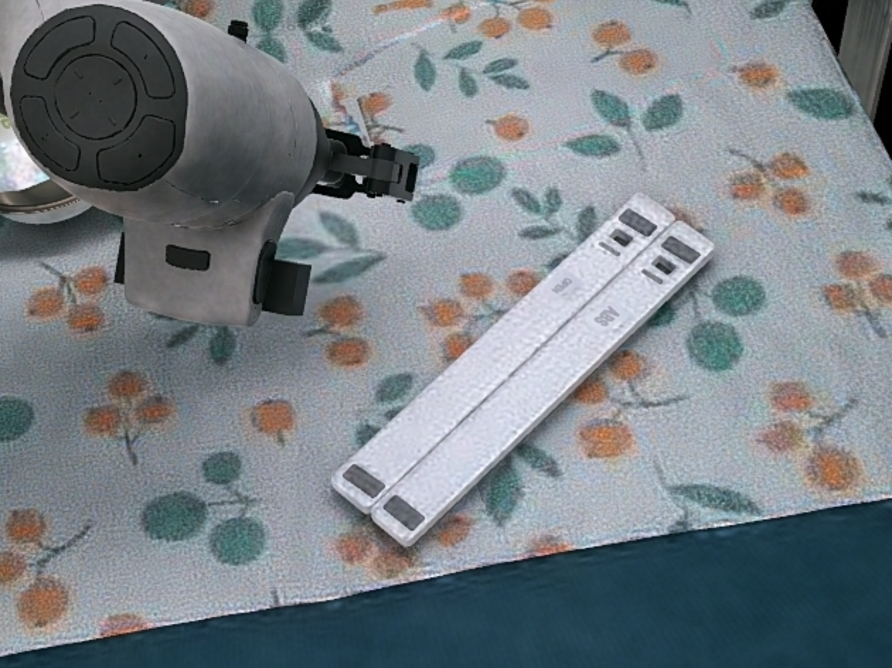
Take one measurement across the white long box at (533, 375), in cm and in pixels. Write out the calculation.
Physical span ≈ 6.2 cm
Opposite edges: (489, 329), (561, 404)
Span in pixels = √((561 - 489)² + (404 - 329)²) = 104 px
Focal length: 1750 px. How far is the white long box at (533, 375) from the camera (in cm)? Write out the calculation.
Depth = focal length × physical span / span in pixels = 1750 × 6.2 / 104 = 104.3 cm
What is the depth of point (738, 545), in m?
0.937
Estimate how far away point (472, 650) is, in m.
0.914
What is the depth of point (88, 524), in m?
0.970
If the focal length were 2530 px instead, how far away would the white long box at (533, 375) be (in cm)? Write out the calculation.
Depth = focal length × physical span / span in pixels = 2530 × 6.2 / 104 = 150.8 cm
